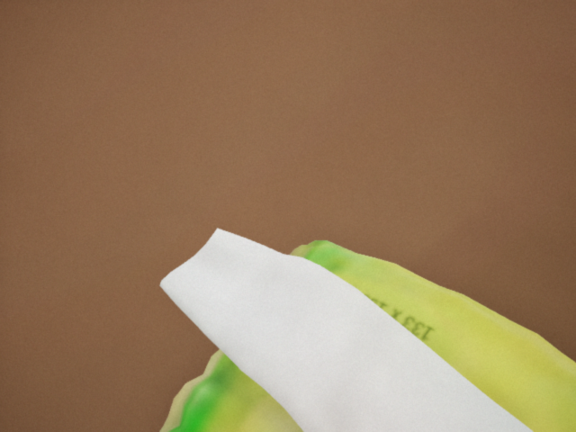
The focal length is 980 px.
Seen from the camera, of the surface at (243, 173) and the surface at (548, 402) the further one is the surface at (243, 173).
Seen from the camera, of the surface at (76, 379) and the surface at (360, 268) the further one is the surface at (76, 379).
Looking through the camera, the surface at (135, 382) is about 32 cm away.
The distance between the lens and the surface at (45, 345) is 33 cm.
